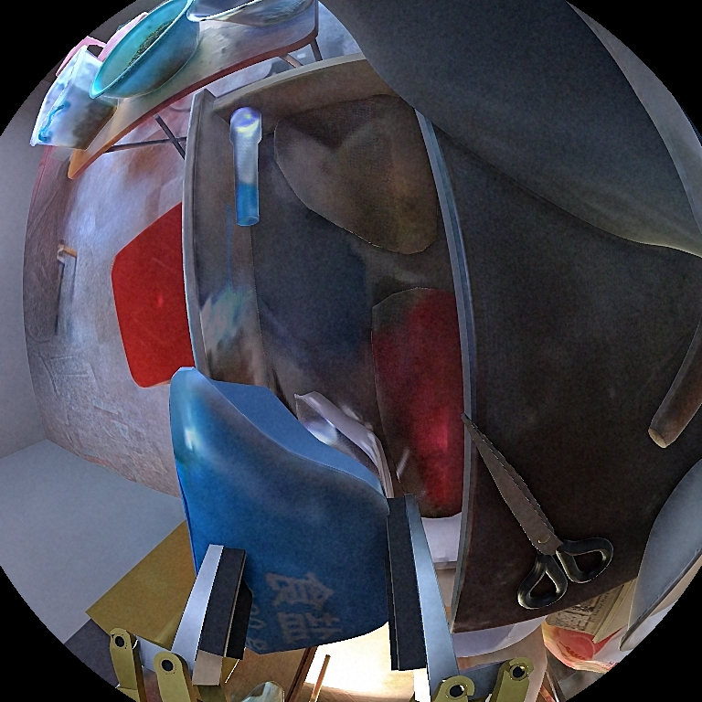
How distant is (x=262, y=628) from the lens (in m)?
0.072

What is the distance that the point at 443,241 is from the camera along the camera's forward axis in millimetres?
212

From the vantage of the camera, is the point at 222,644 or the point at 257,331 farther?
the point at 257,331

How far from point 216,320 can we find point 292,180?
135 millimetres

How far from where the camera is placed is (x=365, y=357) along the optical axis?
24.0 centimetres

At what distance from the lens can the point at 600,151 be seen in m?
0.032

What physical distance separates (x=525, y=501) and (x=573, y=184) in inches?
5.22

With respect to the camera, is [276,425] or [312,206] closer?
[276,425]

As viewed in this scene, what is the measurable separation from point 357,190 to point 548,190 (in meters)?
0.153

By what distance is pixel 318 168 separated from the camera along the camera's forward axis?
20.2 centimetres

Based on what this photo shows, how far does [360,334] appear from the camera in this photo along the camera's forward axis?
0.238m

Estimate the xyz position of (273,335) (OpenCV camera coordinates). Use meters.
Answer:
(-0.071, -0.015, 0.253)

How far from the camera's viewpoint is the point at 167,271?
0.374m

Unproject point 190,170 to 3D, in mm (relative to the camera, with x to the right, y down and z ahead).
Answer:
(-122, -137, 160)

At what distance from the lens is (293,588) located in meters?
0.080

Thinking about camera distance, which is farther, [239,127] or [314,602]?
[239,127]

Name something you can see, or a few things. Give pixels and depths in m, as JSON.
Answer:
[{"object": "dark flat packet", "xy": [348, 179], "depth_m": 0.199}, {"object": "blue plastic packet", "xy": [270, 476], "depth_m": 0.080}, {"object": "scissors", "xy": [512, 481], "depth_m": 0.103}]

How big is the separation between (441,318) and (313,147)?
18.1 centimetres
